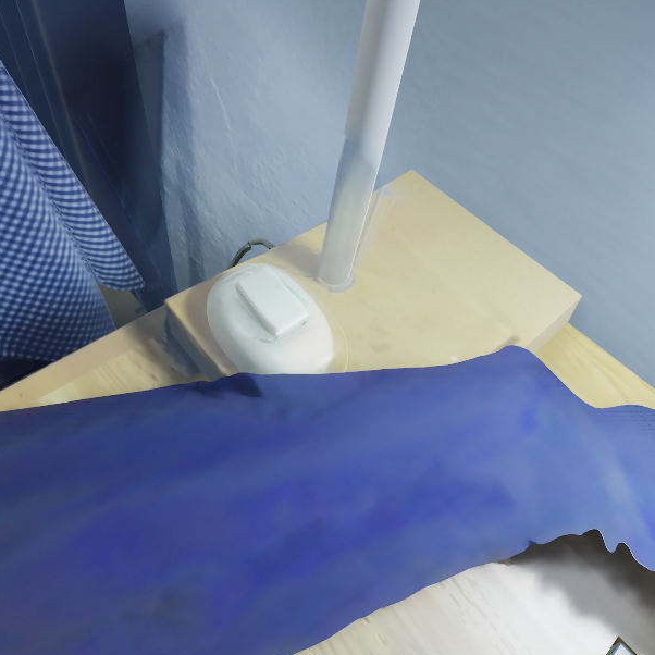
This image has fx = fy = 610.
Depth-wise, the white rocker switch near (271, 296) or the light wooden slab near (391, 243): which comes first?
I'd say the white rocker switch.

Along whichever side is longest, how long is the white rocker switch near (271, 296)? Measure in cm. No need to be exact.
I make the white rocker switch near (271, 296) about 3cm.

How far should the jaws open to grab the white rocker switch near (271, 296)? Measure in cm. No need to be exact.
roughly 2cm

